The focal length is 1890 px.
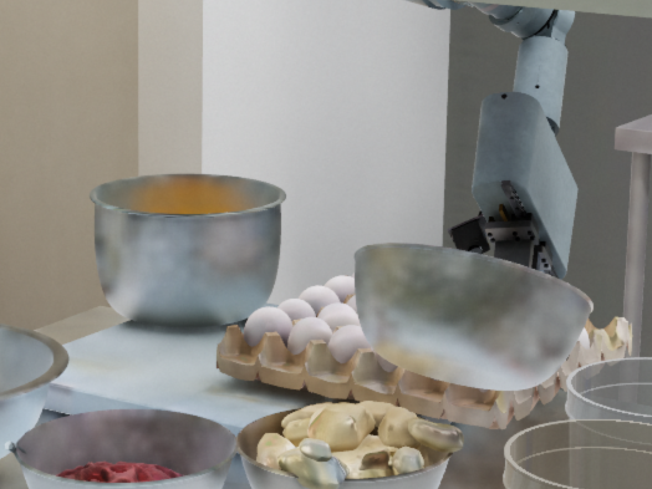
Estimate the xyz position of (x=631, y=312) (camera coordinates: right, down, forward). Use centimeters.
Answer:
(54.5, 12.3, 335.7)

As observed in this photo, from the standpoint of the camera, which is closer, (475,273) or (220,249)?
(475,273)

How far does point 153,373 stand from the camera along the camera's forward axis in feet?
5.857

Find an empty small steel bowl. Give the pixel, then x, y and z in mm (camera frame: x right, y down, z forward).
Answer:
[423, 301], at (68, 40, 1314)

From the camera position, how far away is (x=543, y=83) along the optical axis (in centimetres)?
155.1

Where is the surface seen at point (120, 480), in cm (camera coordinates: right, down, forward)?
(-15.6, 18.0, 145.3)

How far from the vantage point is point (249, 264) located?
6.290 ft

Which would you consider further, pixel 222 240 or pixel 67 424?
pixel 222 240

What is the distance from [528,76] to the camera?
1558 mm

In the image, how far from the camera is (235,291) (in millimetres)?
1917

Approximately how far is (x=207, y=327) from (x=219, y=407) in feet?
0.829

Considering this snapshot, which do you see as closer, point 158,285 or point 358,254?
point 358,254

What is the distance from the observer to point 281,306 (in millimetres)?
1795

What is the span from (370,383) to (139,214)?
1.120 ft

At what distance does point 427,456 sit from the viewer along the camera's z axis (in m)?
1.526

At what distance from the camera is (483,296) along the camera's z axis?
1304 mm

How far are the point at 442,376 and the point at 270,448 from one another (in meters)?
0.156

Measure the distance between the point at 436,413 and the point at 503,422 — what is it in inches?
2.42
